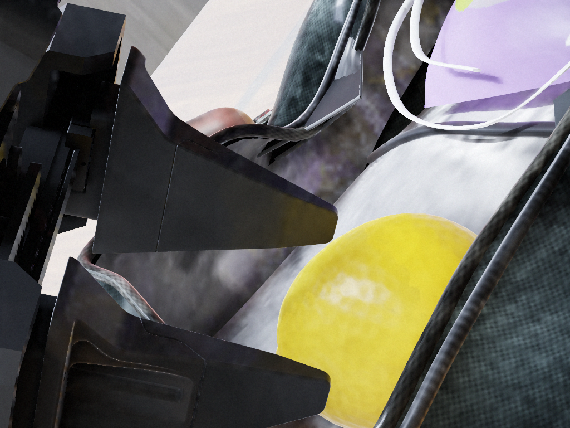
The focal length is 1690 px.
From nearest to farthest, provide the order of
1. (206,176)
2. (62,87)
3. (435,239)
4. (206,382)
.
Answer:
(206,382) < (435,239) < (206,176) < (62,87)

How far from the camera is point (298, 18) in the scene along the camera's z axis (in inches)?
40.34

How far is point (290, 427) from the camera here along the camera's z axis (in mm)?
525

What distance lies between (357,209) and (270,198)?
116 millimetres

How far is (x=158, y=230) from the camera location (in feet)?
1.656

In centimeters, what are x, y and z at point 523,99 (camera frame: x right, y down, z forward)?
(7.9, -3.8, 55.9)

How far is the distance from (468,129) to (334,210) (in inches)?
2.83

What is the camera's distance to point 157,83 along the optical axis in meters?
1.174

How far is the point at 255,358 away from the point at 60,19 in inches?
3.77

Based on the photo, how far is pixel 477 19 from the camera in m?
0.562

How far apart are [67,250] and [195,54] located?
176mm

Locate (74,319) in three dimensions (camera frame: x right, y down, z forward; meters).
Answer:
(-0.048, 0.024, 0.388)

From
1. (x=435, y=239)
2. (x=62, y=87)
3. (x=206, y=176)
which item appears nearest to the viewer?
(x=435, y=239)

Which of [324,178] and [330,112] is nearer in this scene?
[330,112]

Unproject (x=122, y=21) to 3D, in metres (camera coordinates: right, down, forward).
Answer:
(-0.049, -0.058, 0.513)

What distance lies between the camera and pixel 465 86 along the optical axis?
57.0cm

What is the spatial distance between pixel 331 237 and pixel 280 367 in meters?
0.085

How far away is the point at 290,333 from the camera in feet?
1.501

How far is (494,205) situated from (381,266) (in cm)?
9.0

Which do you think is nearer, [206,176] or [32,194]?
[32,194]

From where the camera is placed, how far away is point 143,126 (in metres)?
0.488

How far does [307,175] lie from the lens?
672 millimetres

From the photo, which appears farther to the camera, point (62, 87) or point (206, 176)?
point (62, 87)
